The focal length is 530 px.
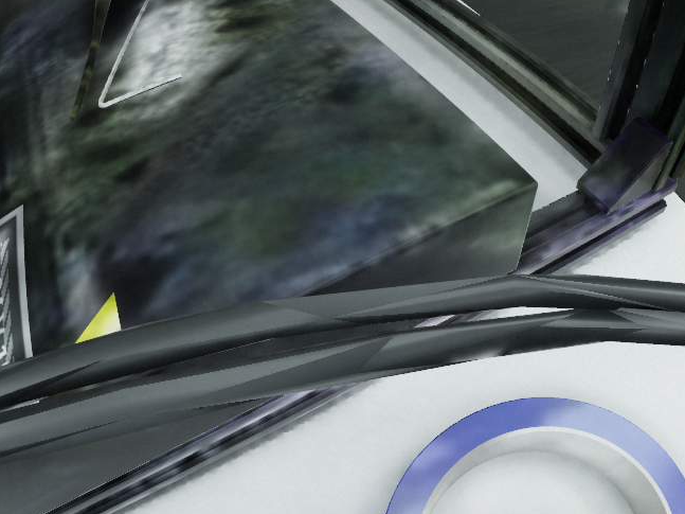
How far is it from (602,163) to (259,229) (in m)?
0.131

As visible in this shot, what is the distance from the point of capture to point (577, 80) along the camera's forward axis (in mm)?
1678

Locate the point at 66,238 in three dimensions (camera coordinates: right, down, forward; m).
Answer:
(-0.084, -0.007, 0.147)

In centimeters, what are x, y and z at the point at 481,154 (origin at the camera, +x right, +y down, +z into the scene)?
(4.0, -3.0, 14.8)

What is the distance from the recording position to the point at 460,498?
160mm

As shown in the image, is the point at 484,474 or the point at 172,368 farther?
the point at 484,474

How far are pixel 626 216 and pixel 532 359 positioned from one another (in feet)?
0.227

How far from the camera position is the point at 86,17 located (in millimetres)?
242

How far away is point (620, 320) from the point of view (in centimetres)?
5.9

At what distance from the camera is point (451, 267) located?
15.0 centimetres

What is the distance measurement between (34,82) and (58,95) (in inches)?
1.11

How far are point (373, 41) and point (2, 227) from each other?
14.7 cm

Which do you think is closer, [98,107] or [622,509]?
[622,509]

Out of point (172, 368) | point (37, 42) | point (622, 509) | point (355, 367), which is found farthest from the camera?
point (37, 42)

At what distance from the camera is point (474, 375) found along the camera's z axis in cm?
18.6

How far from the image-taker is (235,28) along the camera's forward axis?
209 mm

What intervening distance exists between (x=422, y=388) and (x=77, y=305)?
0.392 ft

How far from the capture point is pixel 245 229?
140 millimetres

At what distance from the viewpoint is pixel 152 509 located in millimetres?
170

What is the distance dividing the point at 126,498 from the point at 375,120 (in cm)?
14.8

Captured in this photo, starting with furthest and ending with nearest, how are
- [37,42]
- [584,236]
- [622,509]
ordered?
[37,42] → [584,236] → [622,509]

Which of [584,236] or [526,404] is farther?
[584,236]

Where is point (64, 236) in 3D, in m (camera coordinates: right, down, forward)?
(-0.085, -0.007, 0.147)
